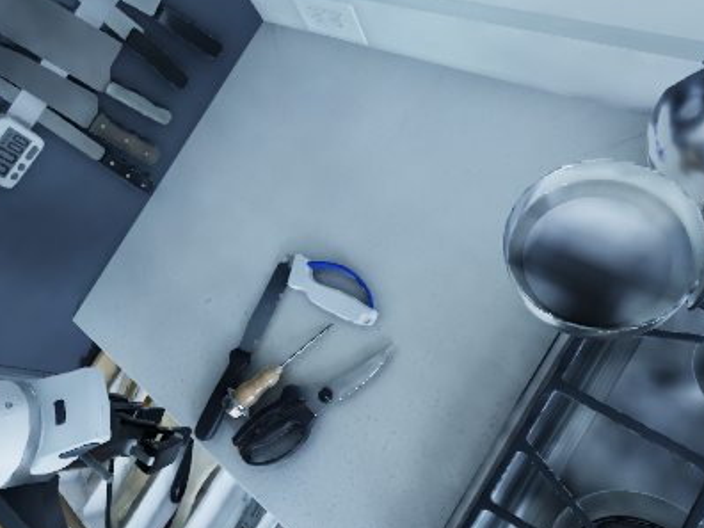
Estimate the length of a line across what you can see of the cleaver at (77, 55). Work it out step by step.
True size: about 7.1 cm
Edge pixels: (68, 72), (95, 27)
Size in pixels = sqrt((95 - 68)^2 + (72 - 27)^2) = 52 px
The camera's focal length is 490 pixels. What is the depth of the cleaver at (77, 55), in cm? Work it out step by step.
Distance = focal length * true size / size in pixels = 490 * 7.1 / 52 = 66.9 cm
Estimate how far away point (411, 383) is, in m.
0.576
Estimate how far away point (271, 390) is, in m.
0.650
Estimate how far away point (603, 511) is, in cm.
47.9
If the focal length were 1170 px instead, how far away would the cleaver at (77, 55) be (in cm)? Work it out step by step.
Distance = focal length * true size / size in pixels = 1170 * 7.1 / 52 = 159.8 cm
